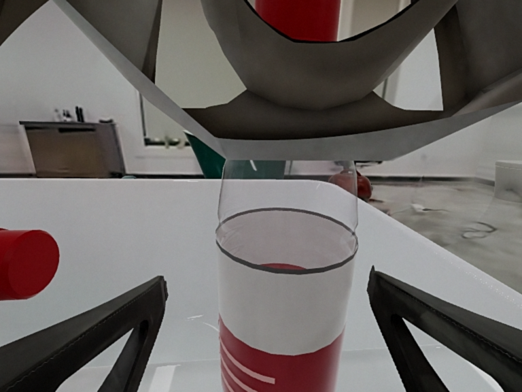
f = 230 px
The gripper must shift which way to line up with the spot at (x=387, y=348), left or right? Answer: right
How much do the fingers need to go left or right to get in line with the spot at (x=387, y=226) in inches? Digits only. Positive means right. Answer: 9.9
How far forward is the spot at (x=387, y=226), measured from the fingertips along where the gripper points in inches? Digits only. Answer: 13.3
